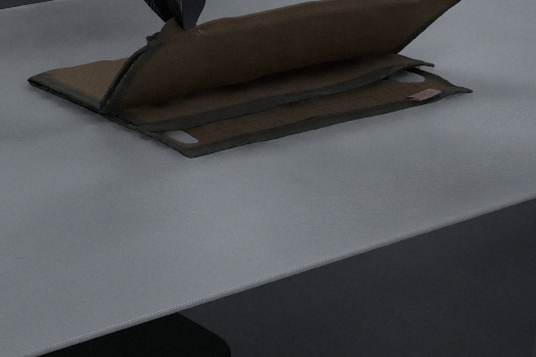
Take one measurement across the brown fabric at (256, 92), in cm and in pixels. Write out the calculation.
Real size: about 10.3 cm
Endpoints: (239, 16), (267, 140)
Size in pixels = sqrt((267 - 239)^2 + (140 - 16)^2) = 127 px
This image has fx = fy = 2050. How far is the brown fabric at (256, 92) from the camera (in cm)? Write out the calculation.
Depth = focal length * real size / size in pixels = 2050 * 10.3 / 127 = 166.3 cm
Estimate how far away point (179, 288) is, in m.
1.36
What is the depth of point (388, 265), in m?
3.42
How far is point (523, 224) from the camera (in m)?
3.66
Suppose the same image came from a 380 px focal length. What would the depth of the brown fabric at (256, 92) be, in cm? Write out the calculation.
Depth = focal length * real size / size in pixels = 380 * 10.3 / 127 = 30.8 cm
